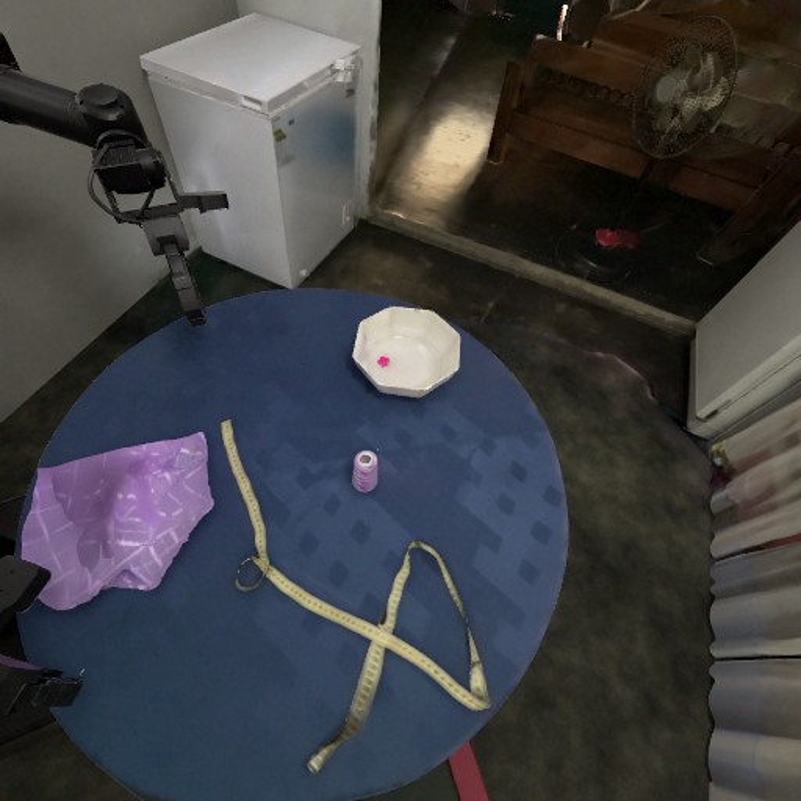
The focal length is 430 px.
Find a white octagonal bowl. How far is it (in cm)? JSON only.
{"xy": [390, 332], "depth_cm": 101.6}
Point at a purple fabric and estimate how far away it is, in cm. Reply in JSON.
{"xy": [68, 521], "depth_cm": 72.8}
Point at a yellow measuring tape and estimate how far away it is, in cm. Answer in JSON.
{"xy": [363, 696], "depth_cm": 64.7}
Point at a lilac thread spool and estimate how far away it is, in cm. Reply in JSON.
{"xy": [366, 468], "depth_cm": 73.9}
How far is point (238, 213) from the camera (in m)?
1.858
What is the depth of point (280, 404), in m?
0.909
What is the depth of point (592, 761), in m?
1.225
